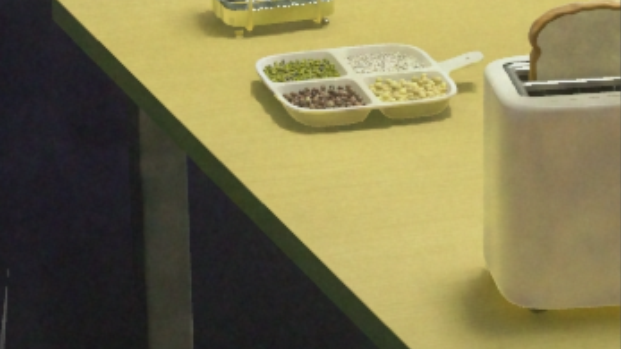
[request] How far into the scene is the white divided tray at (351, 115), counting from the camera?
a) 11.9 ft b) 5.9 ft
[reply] a)
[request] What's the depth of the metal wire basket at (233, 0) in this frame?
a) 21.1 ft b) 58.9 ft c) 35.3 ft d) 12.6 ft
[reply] d)
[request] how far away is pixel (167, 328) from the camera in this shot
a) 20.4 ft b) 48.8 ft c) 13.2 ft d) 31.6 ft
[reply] c)
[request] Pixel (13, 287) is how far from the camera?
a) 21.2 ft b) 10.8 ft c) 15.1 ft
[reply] c)
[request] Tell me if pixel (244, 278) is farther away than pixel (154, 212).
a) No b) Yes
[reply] b)
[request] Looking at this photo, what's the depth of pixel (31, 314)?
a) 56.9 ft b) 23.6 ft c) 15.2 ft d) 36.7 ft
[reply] c)
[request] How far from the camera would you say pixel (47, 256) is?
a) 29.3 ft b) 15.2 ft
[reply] b)
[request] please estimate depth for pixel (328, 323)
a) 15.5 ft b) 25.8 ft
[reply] a)
